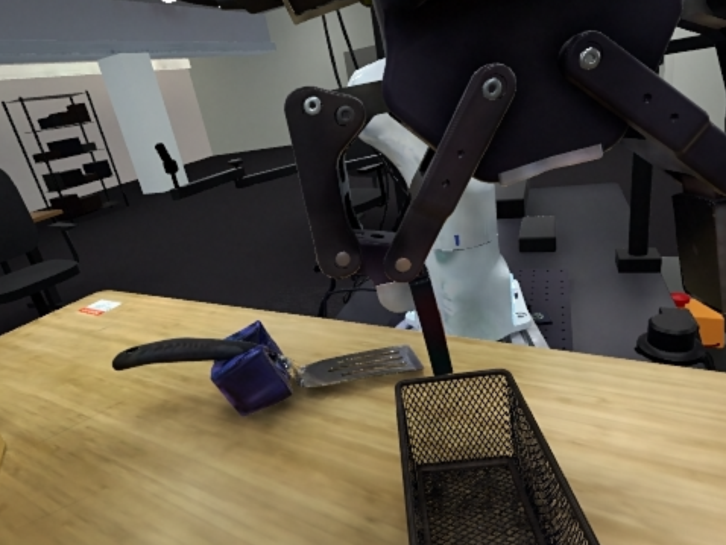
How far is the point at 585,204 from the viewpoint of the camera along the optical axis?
4.320ft

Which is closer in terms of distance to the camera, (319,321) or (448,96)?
(448,96)

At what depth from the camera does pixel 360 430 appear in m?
0.305

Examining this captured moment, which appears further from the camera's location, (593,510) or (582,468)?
(582,468)

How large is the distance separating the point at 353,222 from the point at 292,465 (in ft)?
0.618

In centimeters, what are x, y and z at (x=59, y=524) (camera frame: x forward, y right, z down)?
(26.9, -18.1, 15.0)

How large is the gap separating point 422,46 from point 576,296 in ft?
2.684

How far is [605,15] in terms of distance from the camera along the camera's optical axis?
0.398 feet

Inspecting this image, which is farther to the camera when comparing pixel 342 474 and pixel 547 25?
pixel 342 474

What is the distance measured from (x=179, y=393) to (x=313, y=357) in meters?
0.115

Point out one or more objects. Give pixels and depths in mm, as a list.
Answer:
- black mesh organizer (521, 478): 242 mm

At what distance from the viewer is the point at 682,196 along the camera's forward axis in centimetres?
15.0

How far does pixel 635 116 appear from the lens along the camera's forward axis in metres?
0.123

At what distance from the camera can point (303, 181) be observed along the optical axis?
138 mm

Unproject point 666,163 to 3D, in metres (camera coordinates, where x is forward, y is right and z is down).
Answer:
(0.142, 0.093, -0.034)

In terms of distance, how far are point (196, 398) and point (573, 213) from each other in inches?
46.19

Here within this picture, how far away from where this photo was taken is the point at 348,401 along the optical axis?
33.5 cm

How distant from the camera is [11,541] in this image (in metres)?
0.263
